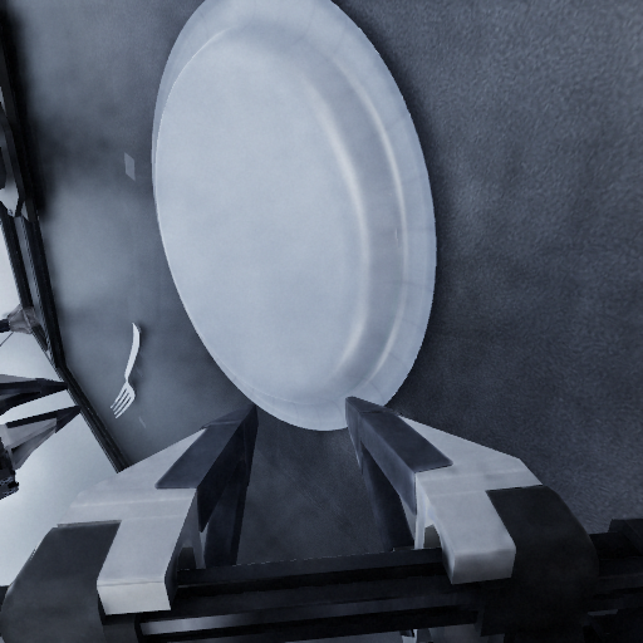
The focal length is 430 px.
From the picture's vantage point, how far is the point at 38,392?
48.3cm

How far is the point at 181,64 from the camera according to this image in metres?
0.276

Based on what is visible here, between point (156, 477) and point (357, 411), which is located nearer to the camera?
point (156, 477)

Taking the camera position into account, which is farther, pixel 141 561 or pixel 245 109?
pixel 245 109

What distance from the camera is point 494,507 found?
0.082 m

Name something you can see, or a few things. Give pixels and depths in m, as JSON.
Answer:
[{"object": "fork", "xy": [135, 358], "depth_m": 0.510}, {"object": "plate", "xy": [280, 308], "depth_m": 0.245}]

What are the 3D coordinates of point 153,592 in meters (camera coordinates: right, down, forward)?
(-0.028, 0.045, 0.071)

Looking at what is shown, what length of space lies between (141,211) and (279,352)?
22.5cm

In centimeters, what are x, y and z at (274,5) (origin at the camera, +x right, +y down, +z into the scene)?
(-2.3, -15.4, 20.8)

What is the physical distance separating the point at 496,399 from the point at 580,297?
0.058 meters

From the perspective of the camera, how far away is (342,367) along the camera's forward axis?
0.747ft

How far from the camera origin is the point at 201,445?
0.375 feet

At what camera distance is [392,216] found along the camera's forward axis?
189mm

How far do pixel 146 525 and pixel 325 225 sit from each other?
151mm

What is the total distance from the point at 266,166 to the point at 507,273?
0.421 feet

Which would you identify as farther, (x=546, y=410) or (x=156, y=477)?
(x=546, y=410)

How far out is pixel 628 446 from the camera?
154 millimetres

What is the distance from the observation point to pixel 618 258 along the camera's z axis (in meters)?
0.139
